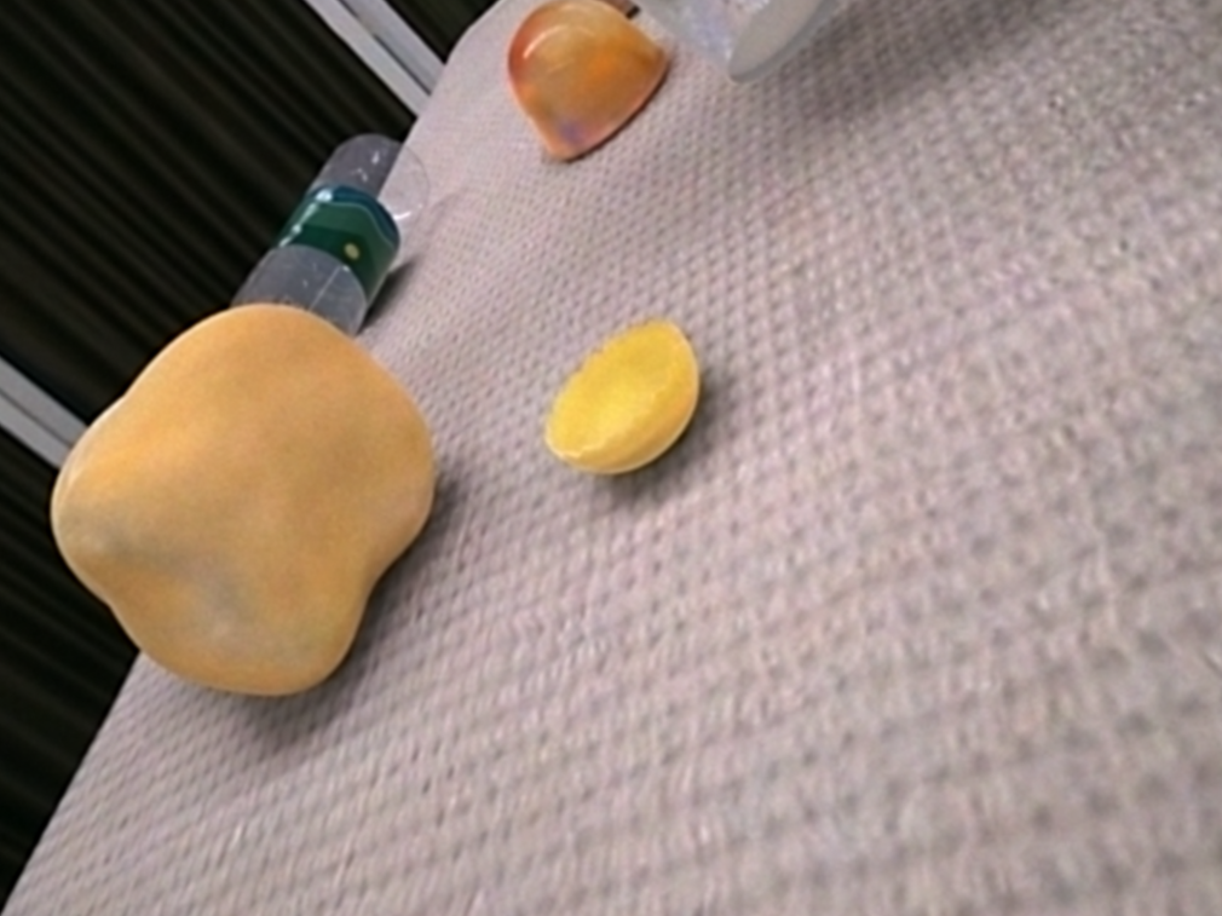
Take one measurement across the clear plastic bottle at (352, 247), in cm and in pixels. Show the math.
True span ≈ 5.9 cm
Edges: (292, 214), (390, 268)
Span in the image = √((390 - 292)² + (268 - 214)²) = 112 px
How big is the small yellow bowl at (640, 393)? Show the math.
True span ≈ 4.5 cm
Edges: (567, 462), (687, 342)
Span in the image = √((687 - 567)² + (462 - 342)²) = 170 px
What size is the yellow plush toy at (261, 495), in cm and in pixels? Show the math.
True span ≈ 11.1 cm
Edges: (129, 635), (382, 368)
Span in the image = √((382 - 129)² + (635 - 368)²) = 368 px
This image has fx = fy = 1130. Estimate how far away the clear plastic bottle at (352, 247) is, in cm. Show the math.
Depth = focal length × true span / span in the image = 1130 × 5.9 / 112 = 59.5 cm
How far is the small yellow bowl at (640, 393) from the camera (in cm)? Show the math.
Depth = focal length × true span / span in the image = 1130 × 4.5 / 170 = 29.9 cm
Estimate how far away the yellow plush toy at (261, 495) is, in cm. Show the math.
Depth = focal length × true span / span in the image = 1130 × 11.1 / 368 = 34.1 cm
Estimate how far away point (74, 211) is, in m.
0.92
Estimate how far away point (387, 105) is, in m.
1.16
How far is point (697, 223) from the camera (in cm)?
39.8
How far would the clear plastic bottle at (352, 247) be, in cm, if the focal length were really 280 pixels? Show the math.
Depth = focal length × true span / span in the image = 280 × 5.9 / 112 = 14.8 cm
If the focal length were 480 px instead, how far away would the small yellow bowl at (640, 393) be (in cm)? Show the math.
Depth = focal length × true span / span in the image = 480 × 4.5 / 170 = 12.7 cm
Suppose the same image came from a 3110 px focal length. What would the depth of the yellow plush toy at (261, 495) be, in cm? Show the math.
Depth = focal length × true span / span in the image = 3110 × 11.1 / 368 = 93.8 cm
